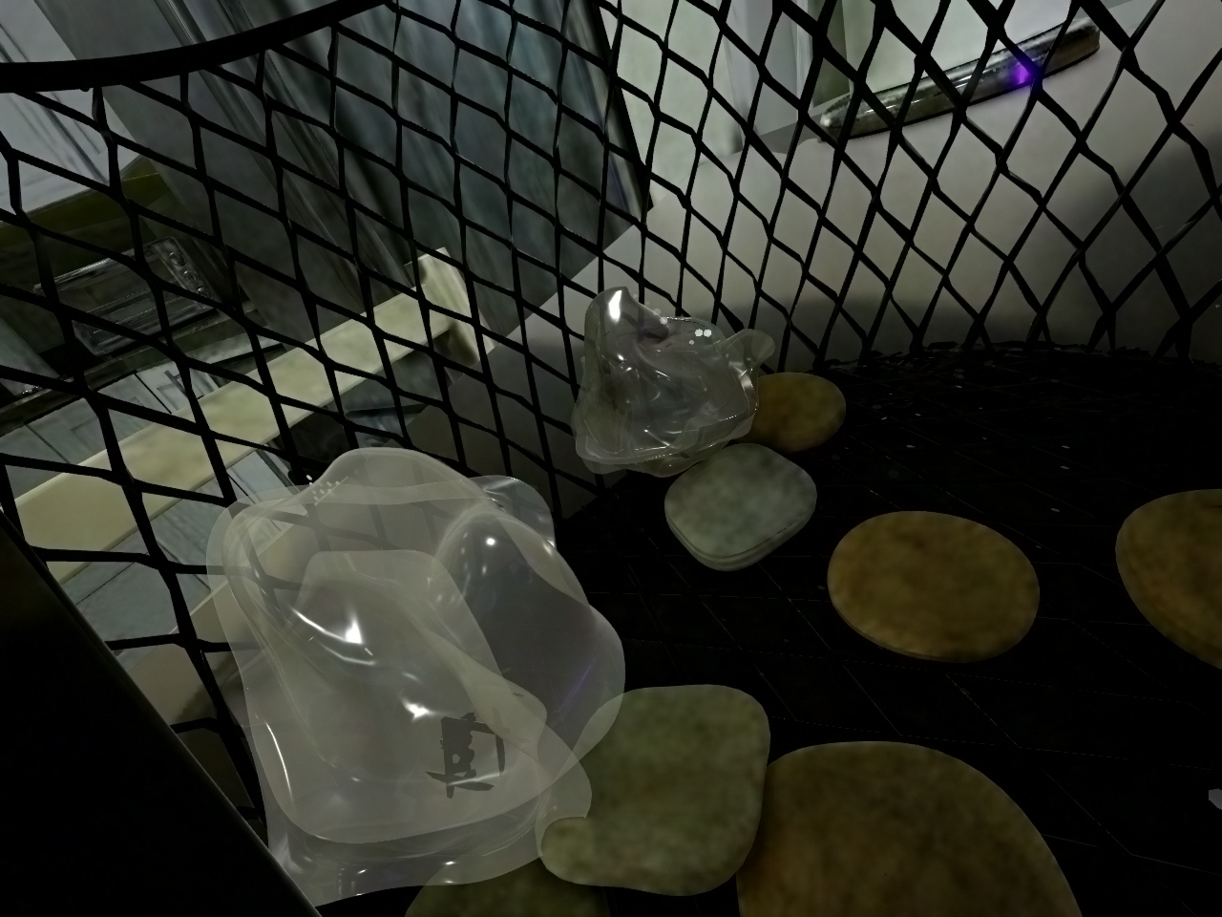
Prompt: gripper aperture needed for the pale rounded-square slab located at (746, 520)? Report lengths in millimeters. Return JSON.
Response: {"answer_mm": 24}

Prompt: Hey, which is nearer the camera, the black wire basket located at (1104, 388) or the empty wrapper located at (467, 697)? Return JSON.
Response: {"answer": "empty wrapper"}

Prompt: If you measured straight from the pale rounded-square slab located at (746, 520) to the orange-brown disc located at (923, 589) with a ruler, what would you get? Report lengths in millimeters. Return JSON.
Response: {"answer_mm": 25}

